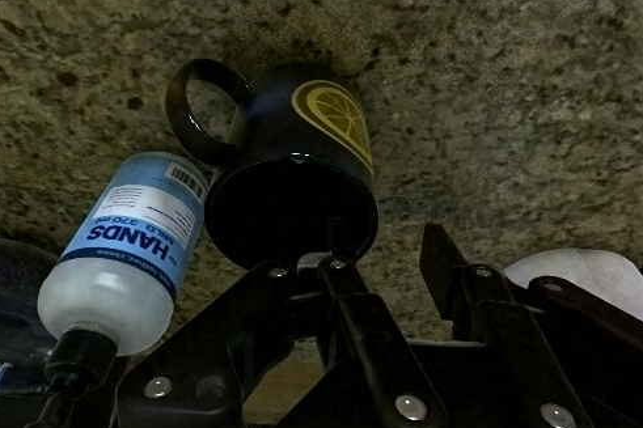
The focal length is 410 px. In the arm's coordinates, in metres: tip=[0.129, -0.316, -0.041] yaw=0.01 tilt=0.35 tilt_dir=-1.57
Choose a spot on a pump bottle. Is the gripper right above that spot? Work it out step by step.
Pump bottle: at (121, 285)
Going straight down, the gripper lands at: (372, 168)
Error right in the image ~ -0.122 m
Error up in the image ~ -0.043 m
Image right, in the arm's axes = (cos(yaw), sin(yaw)) = (cos(0.01), sin(0.01)) = (1.000, 0.010)
Image up, in the arm's axes = (-sin(yaw), cos(yaw)) = (-0.010, 1.000)
Move = error right * image right + error up * image up = -0.122 * (1.000, 0.010) + (-0.043) * (-0.010, 1.000) = (-0.122, -0.044) m
New position = tip + move = (0.129, -0.316) + (-0.122, -0.044) = (0.007, -0.360) m
Length of the move = sqrt((-0.122)**2 + (-0.044)**2) = 0.130 m
Lined up (within 0.02 m)? 0.130 >= 0.02, so no
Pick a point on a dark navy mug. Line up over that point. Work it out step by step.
Dark navy mug: at (258, 156)
Going straight down, the gripper lands at: (372, 168)
Error right in the image ~ -0.055 m
Error up in the image ~ 0.027 m
Image right, in the arm's axes = (cos(yaw), sin(yaw)) = (cos(0.01), sin(0.01)) = (1.000, 0.010)
Image up, in the arm's axes = (-sin(yaw), cos(yaw)) = (-0.010, 1.000)
Move = error right * image right + error up * image up = -0.055 * (1.000, 0.010) + 0.027 * (-0.010, 1.000) = (-0.055, 0.026) m
New position = tip + move = (0.129, -0.316) + (-0.055, 0.026) = (0.074, -0.290) m
Length of the move = sqrt((-0.055)**2 + 0.026**2) = 0.061 m
Lined up before the move (within 0.02 m)? 0.061 >= 0.02, so no
